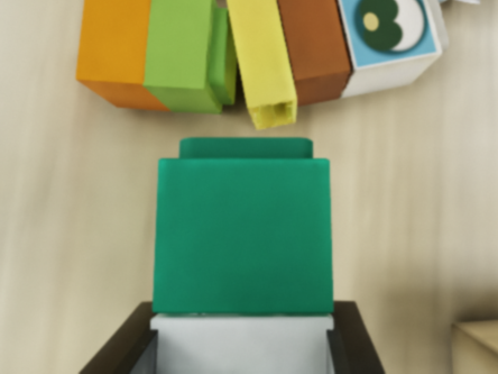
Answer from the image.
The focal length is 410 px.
Along the approach direction, how far is the narrow yellow brick past the fingertips?
Answer:
roughly 4.6 centimeters
